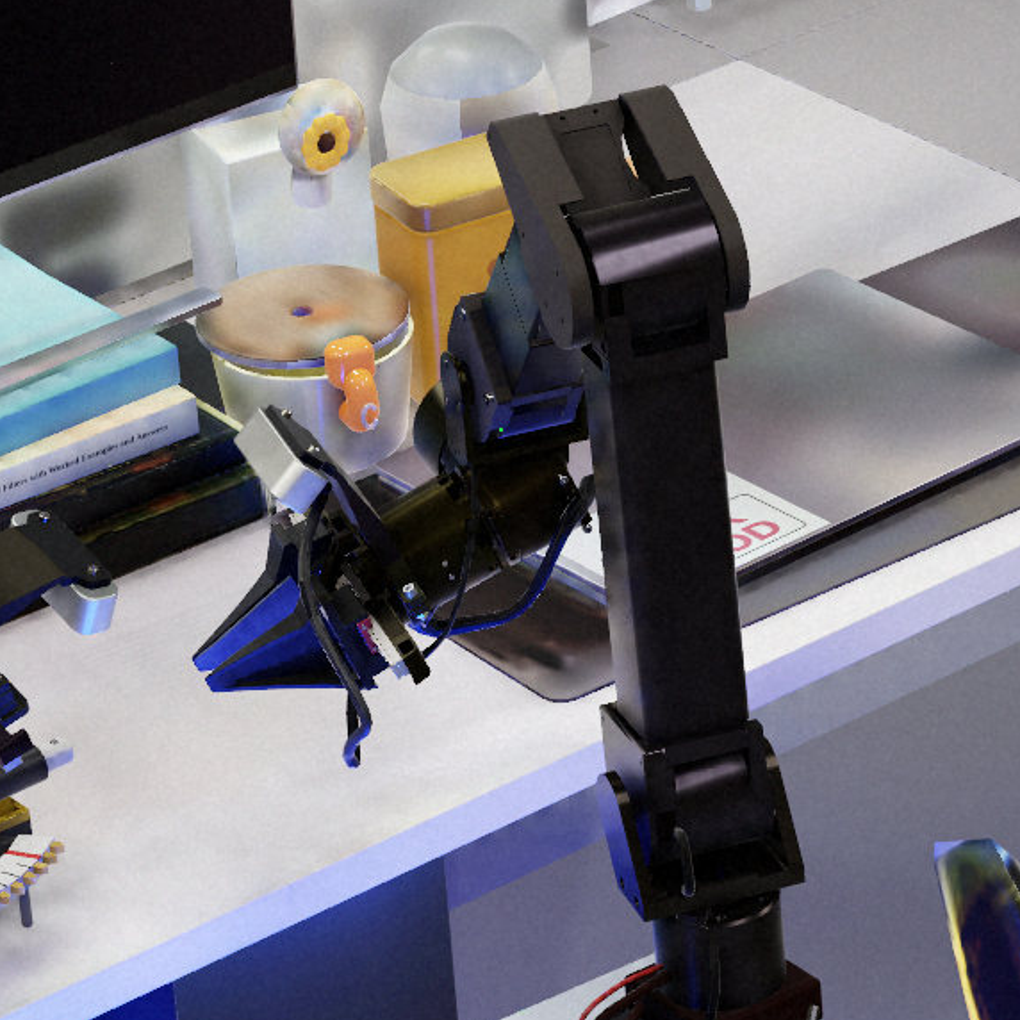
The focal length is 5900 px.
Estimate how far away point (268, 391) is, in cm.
328.3
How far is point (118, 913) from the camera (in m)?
2.93
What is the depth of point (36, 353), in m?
3.25
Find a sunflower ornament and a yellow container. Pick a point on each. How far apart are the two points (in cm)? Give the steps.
Sunflower ornament: pixel (314, 132), depth ≈ 333.7 cm
Yellow container: pixel (428, 186), depth ≈ 333.1 cm
Gap in the image plane ≈ 7.1 cm
Depth gap = 333.7 − 333.1 = 0.6 cm
Straight-line distance = √(gap in the image plane² + depth gap²) = √(7.1² + 0.6²) = 7.1 cm
